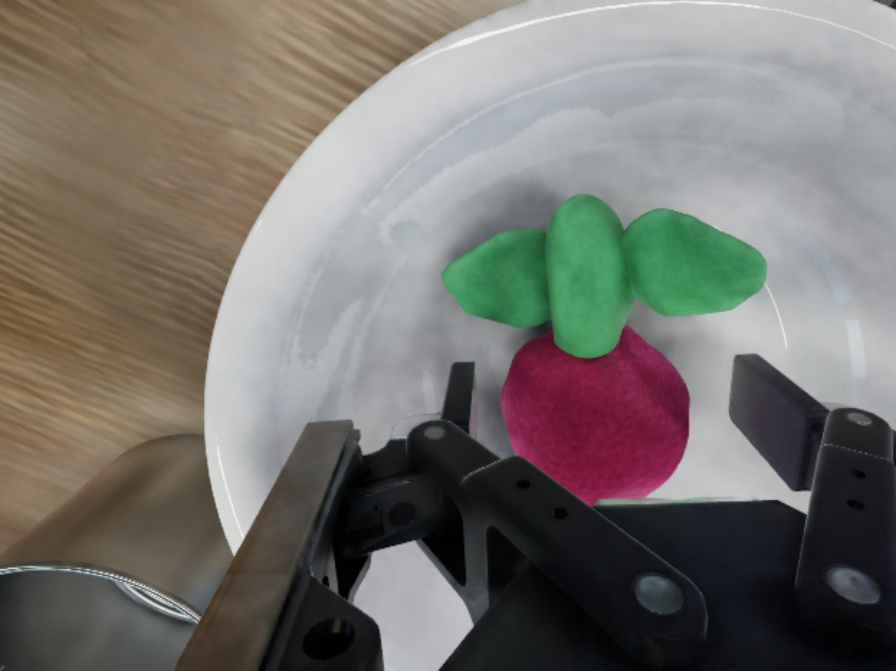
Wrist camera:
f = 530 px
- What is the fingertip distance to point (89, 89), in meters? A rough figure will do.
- The fingertips are 0.18 m from point (89, 89).
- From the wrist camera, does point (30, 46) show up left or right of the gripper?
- For point (30, 46), it's left.
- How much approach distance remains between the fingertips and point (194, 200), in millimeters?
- Roughly 24 mm ahead of the tips.
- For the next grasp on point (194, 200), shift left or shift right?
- It's left for point (194, 200).
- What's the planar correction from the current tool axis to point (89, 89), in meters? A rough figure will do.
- It's 0.16 m left and 0.09 m up in the gripper's frame.
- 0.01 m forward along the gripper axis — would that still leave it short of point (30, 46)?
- Yes.
